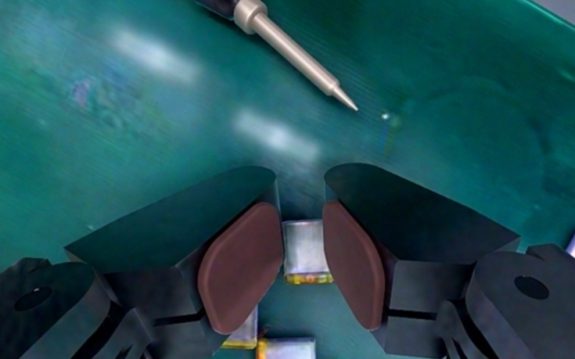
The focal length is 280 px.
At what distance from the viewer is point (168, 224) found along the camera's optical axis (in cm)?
7.3

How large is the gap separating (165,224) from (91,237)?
0.016m

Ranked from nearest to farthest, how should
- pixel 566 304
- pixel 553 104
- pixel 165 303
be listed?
pixel 566 304 → pixel 165 303 → pixel 553 104

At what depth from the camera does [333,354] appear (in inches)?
4.70

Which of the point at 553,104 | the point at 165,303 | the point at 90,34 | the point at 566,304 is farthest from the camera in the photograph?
the point at 90,34

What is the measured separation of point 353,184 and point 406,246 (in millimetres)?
29

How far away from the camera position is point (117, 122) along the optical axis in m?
0.127

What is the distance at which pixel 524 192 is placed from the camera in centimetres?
10.4

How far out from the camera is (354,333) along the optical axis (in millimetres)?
118

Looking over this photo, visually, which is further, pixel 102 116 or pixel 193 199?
pixel 102 116

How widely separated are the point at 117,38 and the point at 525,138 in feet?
0.575

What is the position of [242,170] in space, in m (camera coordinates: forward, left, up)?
(0.096, 0.014, 0.003)

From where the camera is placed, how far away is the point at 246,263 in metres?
0.076

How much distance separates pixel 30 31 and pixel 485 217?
181 millimetres

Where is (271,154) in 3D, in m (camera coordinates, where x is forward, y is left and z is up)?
(0.119, 0.005, 0.011)

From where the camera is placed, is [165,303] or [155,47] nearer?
[165,303]

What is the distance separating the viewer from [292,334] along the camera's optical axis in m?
0.122

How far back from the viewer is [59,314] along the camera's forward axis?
5.1 centimetres

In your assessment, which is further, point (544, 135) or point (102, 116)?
point (102, 116)

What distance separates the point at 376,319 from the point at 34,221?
147 millimetres

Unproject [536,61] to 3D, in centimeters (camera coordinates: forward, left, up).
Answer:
(10.1, -10.4, 4.9)

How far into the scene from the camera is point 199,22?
120 millimetres

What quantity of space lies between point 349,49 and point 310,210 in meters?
0.069
